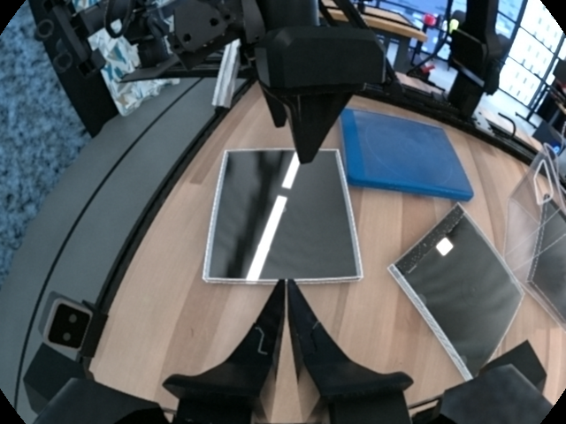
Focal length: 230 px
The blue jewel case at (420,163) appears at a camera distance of 0.231 m.
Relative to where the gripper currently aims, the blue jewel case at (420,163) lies 0.159 m right and 0.030 m up.
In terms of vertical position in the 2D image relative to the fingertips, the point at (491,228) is further up.
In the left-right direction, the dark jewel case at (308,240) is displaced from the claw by 0.019 m right.
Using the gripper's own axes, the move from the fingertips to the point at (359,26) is 0.106 m right, 0.208 m up and 0.248 m forward.
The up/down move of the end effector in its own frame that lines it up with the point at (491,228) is 0.022 m down.
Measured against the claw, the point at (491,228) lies right.
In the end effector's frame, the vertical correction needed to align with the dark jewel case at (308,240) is 0.017 m down.
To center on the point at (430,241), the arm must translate right.
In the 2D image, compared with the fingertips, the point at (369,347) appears lower.
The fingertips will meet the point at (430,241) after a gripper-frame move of 0.135 m right, 0.020 m down and 0.061 m forward.
